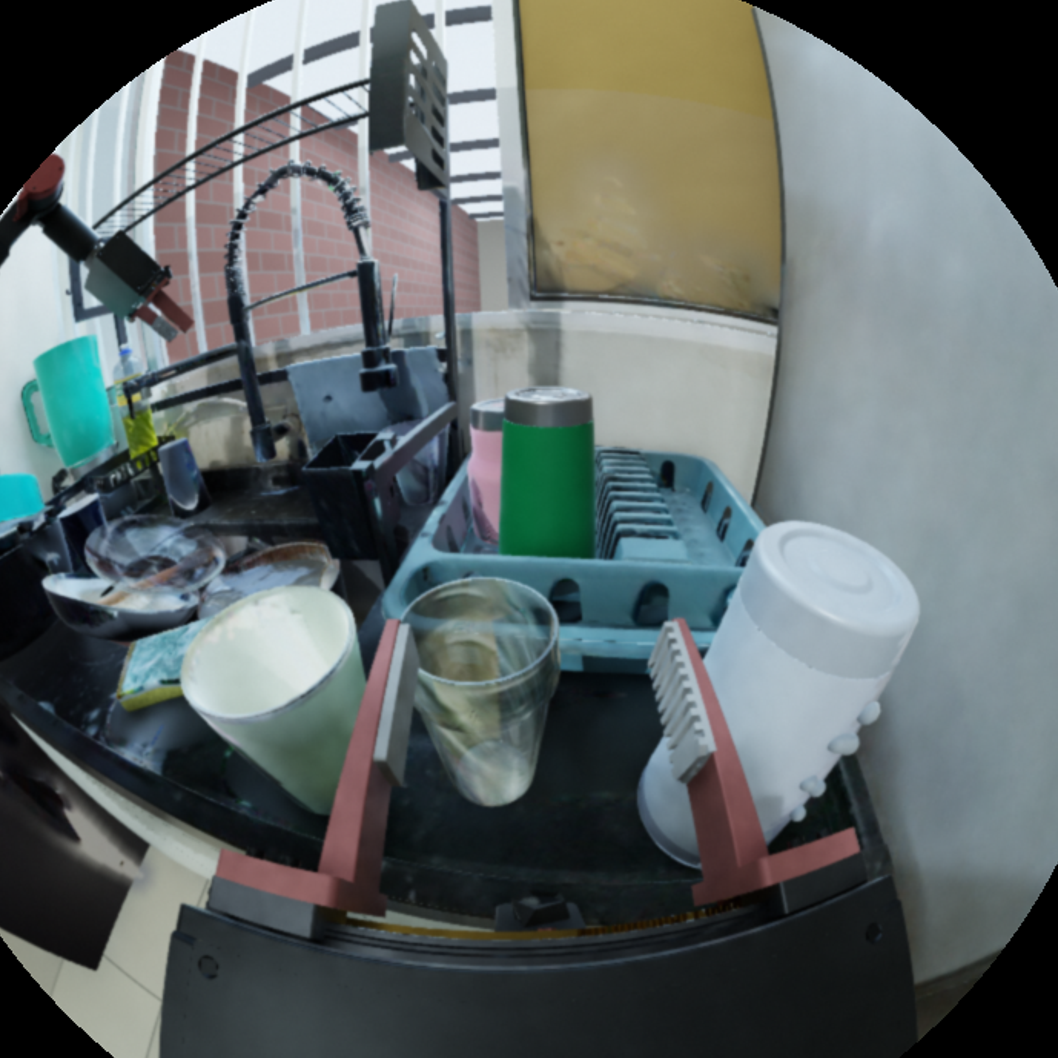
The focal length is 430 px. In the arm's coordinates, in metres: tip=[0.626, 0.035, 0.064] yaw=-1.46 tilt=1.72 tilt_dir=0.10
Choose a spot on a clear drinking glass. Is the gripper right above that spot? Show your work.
Clear drinking glass: pixel (493, 627)
Going straight down, the gripper lands at: (532, 835)
Error right in the picture ~ -0.018 m
Error up in the picture ~ 0.074 m
Picture right, in the arm's axes = (cos(yaw), sin(yaw)) = (cos(-1.46), sin(-1.46)) = (0.111, -0.994)
Picture up, in the arm's axes = (-sin(yaw), cos(yaw)) = (0.994, 0.111)
Move = error right * picture right + error up * picture up = -0.018 * (0.111, -0.994) + 0.074 * (0.994, 0.111) = (0.072, 0.026) m
Goal = tip + move = (0.626, 0.035) + (0.072, 0.026) = (0.698, 0.061) m
Distance to move = sqrt(0.072**2 + 0.026**2) = 0.077 m
Lined up (within 0.02 m)? 0.077 >= 0.02, so no
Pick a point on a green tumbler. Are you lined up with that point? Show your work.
Green tumbler: pixel (553, 424)
Going straight down, the gripper lands at: (532, 835)
Error right in the picture ~ 0.025 m
Error up in the picture ~ 0.217 m
Picture right, in the arm's axes = (cos(yaw), sin(yaw)) = (cos(-1.46), sin(-1.46)) = (0.111, -0.994)
Picture up, in the arm's axes = (-sin(yaw), cos(yaw)) = (0.994, 0.111)
Move = error right * picture right + error up * picture up = 0.025 * (0.111, -0.994) + 0.217 * (0.994, 0.111) = (0.218, -0.001) m
Goal = tip + move = (0.626, 0.035) + (0.218, -0.001) = (0.844, 0.034) m
Distance to move = sqrt(0.218**2 + (-0.001)**2) = 0.218 m
Lined up (within 0.02 m)? 0.218 >= 0.02, so no
